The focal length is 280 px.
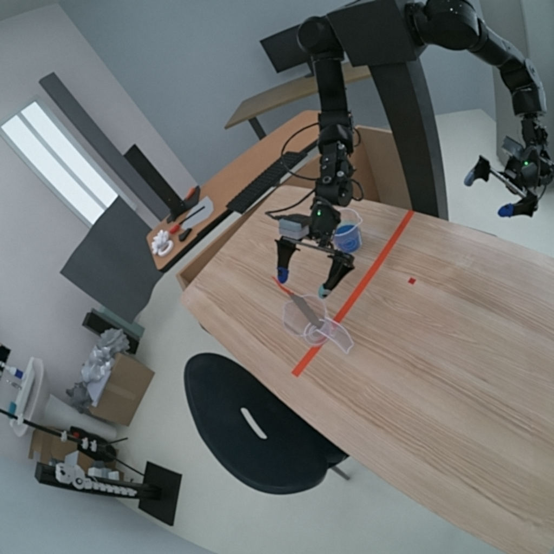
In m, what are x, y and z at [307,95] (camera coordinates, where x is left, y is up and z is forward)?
(-0.215, 1.279, 1.693)

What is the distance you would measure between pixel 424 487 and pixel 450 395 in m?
0.169

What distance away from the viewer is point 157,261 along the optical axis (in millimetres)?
1121

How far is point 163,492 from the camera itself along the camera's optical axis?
1171 millimetres

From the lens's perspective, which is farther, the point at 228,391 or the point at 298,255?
the point at 298,255

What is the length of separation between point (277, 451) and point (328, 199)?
0.538 meters

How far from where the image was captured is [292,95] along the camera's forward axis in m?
1.766

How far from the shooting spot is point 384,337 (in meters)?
0.534

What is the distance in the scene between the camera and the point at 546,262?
0.423 m

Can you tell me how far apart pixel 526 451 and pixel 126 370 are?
1953 millimetres

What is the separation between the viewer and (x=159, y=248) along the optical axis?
3.882 ft

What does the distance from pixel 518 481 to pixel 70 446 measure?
205.6 cm

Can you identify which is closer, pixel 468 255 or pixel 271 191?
pixel 468 255

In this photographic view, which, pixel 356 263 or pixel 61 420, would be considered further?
pixel 61 420

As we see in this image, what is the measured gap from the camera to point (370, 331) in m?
0.556

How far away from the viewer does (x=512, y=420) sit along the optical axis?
1.045 feet

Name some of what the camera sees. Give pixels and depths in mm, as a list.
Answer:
- orange tape [406, 219]: 680 mm
- keyboard [267, 178]: 1069 mm
- grey metal plate [295, 297]: 521 mm

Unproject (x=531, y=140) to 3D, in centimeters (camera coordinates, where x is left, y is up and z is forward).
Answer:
(-52.0, 27.9, 36.0)
